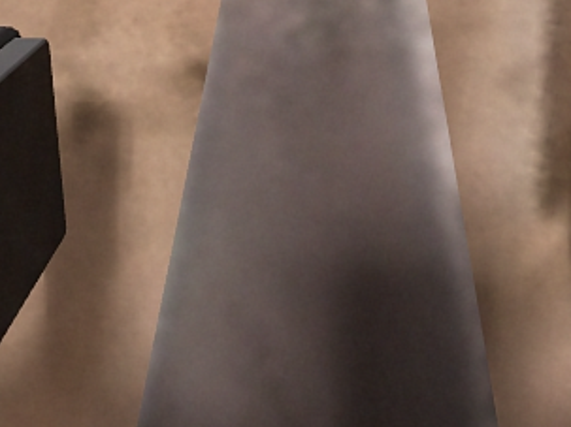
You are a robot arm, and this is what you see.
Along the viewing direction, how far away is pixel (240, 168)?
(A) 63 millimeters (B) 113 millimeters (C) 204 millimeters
B
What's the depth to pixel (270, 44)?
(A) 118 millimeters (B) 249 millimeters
A
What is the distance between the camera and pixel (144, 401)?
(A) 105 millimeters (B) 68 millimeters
A
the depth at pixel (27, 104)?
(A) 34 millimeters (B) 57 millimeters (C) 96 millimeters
C
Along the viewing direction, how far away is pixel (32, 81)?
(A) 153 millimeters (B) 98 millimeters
B
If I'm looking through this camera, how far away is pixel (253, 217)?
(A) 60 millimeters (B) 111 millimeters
B
